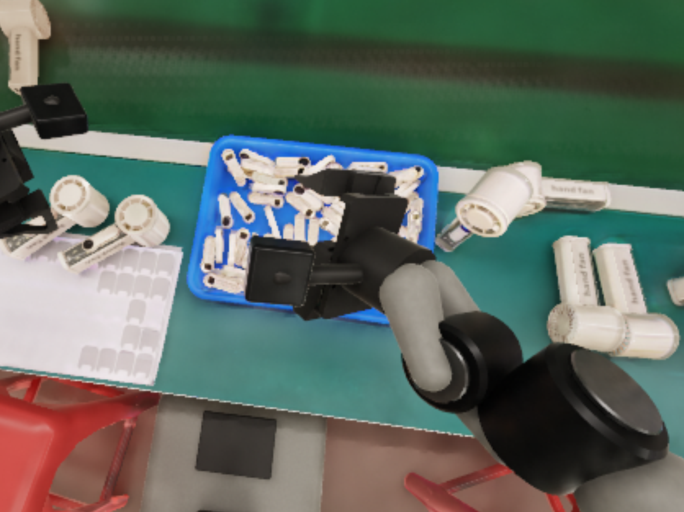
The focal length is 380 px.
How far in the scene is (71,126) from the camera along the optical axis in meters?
0.305

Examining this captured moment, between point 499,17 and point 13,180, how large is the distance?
2.548ft

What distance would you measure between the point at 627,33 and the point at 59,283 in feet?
3.262

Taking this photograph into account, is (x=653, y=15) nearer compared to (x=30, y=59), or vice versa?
(x=30, y=59)

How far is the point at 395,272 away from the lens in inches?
10.48

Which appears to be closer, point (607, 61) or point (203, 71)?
point (203, 71)

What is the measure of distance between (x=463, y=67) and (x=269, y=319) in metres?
0.523

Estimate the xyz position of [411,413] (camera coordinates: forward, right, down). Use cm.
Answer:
(52.2, 8.6, 21.3)

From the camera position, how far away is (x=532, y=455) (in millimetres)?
207

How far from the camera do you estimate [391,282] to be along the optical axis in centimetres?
26.3

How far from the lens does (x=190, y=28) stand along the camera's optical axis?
0.656m

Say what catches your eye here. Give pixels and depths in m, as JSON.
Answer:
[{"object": "blue tray", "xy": [220, 172], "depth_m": 0.566}, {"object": "white handheld fan", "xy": [67, 206], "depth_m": 0.476}]

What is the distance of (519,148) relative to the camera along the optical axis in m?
0.669

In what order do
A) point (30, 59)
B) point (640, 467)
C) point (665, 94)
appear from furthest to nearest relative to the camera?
point (665, 94) > point (30, 59) > point (640, 467)

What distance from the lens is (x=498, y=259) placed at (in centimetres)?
60.9

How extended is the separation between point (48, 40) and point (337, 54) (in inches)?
19.80

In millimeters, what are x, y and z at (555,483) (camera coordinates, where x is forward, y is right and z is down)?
(208, 104, 116)

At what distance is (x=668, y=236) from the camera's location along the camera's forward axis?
659 mm
